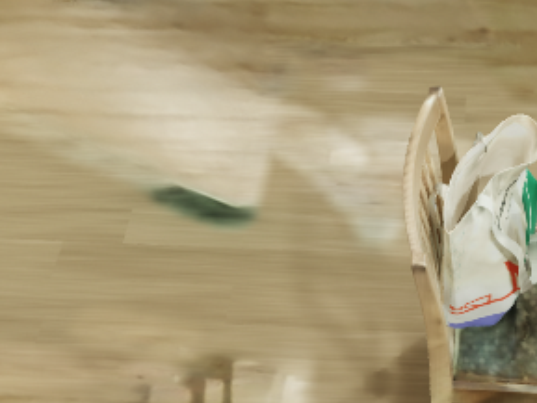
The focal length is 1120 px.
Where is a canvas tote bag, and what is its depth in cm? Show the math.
Position in the image: (482, 223)
Opposite edges: (473, 326), (507, 119)
Size in the image = √((507 − 473)² + (326 − 119)²) = 210 px
Physical size ≈ 46.3 cm
Depth = focal length × physical size / size in the image = 1120 × 46.3 / 210 = 246.9 cm
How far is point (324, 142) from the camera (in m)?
3.43
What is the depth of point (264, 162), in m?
3.38
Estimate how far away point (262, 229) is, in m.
3.21
